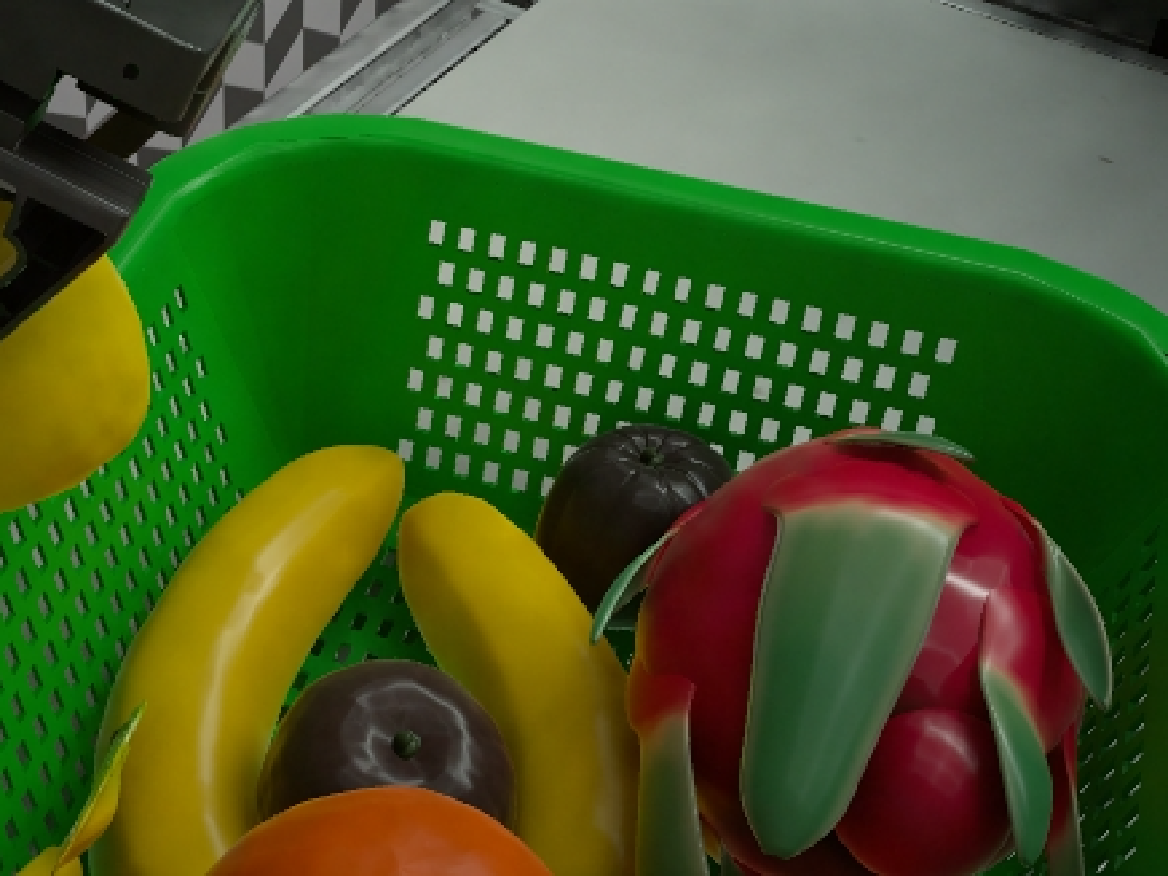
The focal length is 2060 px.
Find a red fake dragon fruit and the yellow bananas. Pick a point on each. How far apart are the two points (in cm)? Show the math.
Red fake dragon fruit: at (890, 665), depth ~ 38.2 cm
Yellow bananas: at (95, 826), depth ~ 40.0 cm
Gap across the image ~ 15.3 cm
Depth gap = 40.0 - 38.2 = 1.8 cm
Distance = sqrt(gap across the image**2 + depth gap**2) = sqrt(15.3**2 + 1.8**2) = 15.4 cm
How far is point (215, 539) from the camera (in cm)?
47.8
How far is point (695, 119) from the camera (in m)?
0.71
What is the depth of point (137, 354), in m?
0.38
